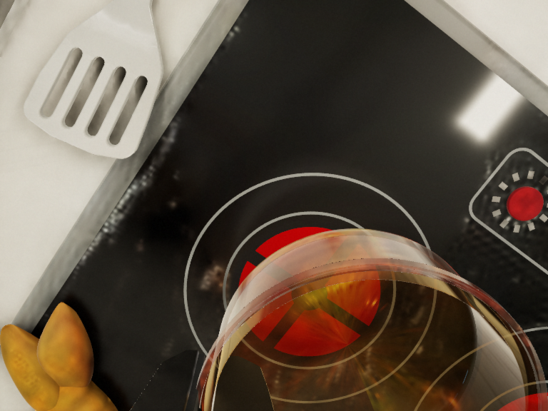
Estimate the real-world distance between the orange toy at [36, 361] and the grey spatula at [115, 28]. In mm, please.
Looks like 119 millimetres.
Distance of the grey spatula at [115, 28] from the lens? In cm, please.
The camera is 16 centimetres from the grey spatula at [115, 28].
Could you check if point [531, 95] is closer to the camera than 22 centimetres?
yep
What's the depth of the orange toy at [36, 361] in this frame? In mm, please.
Somewhere near 186 millimetres.
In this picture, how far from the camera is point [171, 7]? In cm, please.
Approximately 16 centimetres.
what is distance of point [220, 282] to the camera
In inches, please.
Roughly 7 inches.
